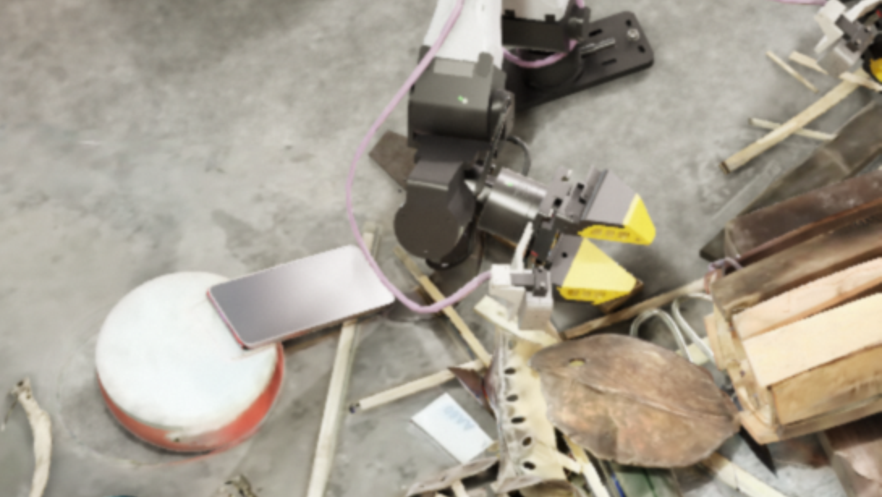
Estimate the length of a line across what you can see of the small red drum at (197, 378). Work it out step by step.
Real size ≈ 18.0 cm
Opposite edges: (128, 294), (243, 435)
Apparent size = √((243 - 128)² + (435 - 294)²) = 182 px
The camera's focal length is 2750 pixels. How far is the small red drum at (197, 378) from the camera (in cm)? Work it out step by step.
Distance from the camera = focal length · real size / apparent size = 2750 · 18.0 / 182 = 272.0 cm
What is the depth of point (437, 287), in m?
2.636
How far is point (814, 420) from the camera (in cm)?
236.1
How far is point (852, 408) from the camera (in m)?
2.363
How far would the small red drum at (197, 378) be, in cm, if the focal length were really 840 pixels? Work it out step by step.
Distance from the camera = focal length · real size / apparent size = 840 · 18.0 / 182 = 83.1 cm
